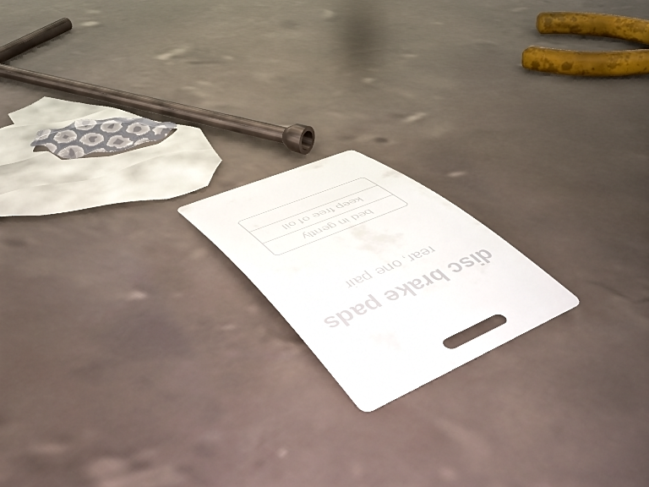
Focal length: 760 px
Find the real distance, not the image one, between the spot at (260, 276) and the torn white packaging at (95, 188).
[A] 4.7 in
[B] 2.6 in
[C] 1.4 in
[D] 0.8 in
A
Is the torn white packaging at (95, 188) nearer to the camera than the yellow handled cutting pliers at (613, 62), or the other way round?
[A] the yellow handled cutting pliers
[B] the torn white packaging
B
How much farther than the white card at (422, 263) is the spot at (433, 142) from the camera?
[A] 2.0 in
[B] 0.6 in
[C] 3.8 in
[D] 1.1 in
C
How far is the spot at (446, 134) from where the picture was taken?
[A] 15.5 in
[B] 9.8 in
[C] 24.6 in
A
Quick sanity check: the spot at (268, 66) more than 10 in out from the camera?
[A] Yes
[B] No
A
